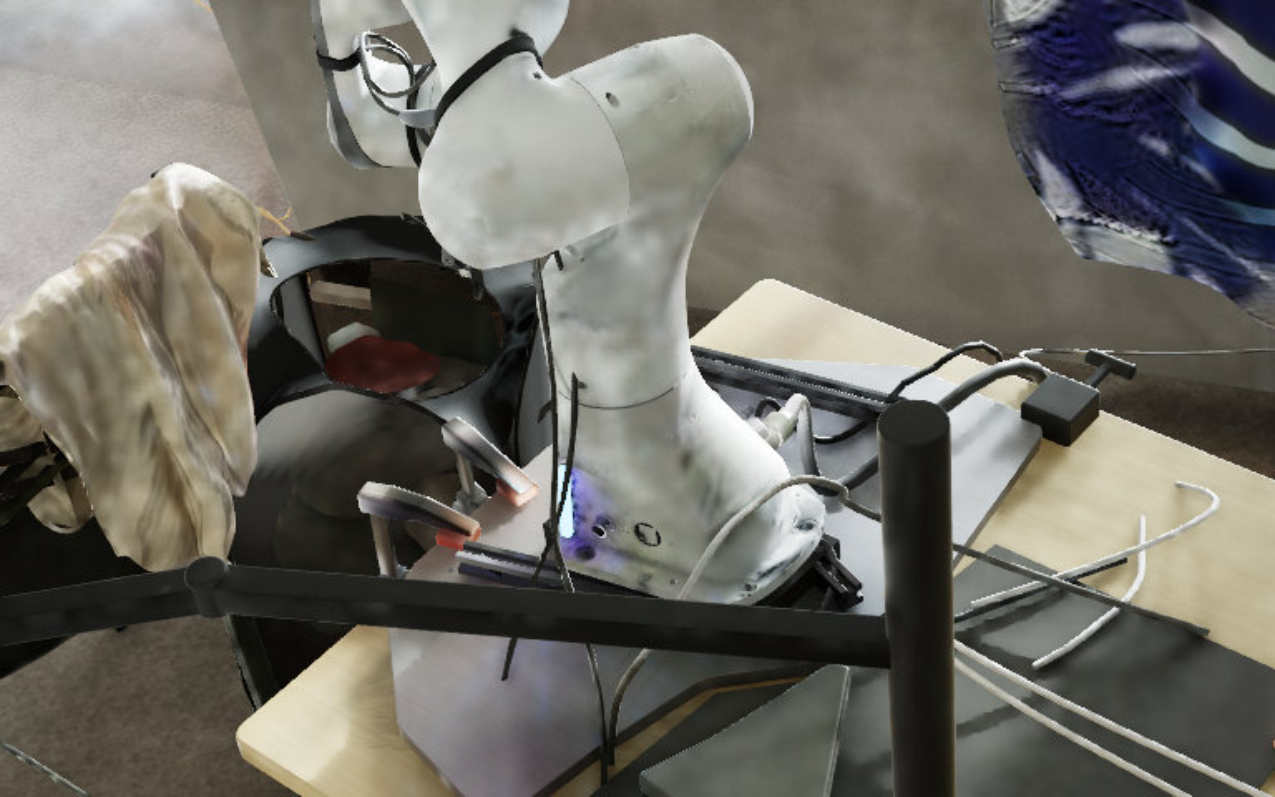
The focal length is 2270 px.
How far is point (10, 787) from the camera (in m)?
2.710
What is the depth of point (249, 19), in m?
2.921
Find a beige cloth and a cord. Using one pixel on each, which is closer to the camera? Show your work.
Beige cloth: pixel (136, 303), depth ≈ 197.6 cm
Cord: pixel (1035, 573), depth ≈ 170.4 cm
Comparison: 170.4 < 197.6
Closer to the camera: cord
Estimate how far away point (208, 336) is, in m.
2.052
